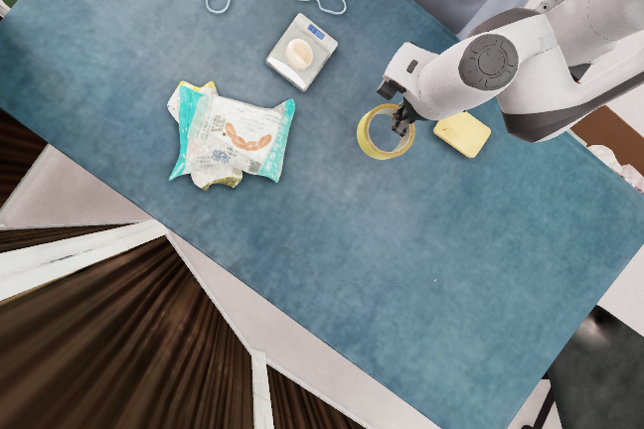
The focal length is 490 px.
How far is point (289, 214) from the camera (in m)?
1.057
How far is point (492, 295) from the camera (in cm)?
111.5
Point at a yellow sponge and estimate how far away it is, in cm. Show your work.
Location: (472, 130)
Opposite edges: (451, 145), (473, 116)
Span in the image = √((473 − 451)² + (145 − 116)²) = 36 px
Actual span ≈ 7.9 cm
Depth = focal length × actual span ÷ span in the image = 490 × 7.9 ÷ 36 = 107.5 cm
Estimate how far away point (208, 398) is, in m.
1.005
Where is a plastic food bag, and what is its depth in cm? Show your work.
Location: (218, 176)
Opposite edges: (192, 180), (242, 175)
Span in the image = √((242 − 192)² + (180 − 175)²) = 50 px
Actual span ≈ 10.3 cm
Depth = focal length × actual span ÷ span in the image = 490 × 10.3 ÷ 50 = 100.9 cm
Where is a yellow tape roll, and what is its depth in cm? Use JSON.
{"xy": [384, 109], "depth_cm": 93.3}
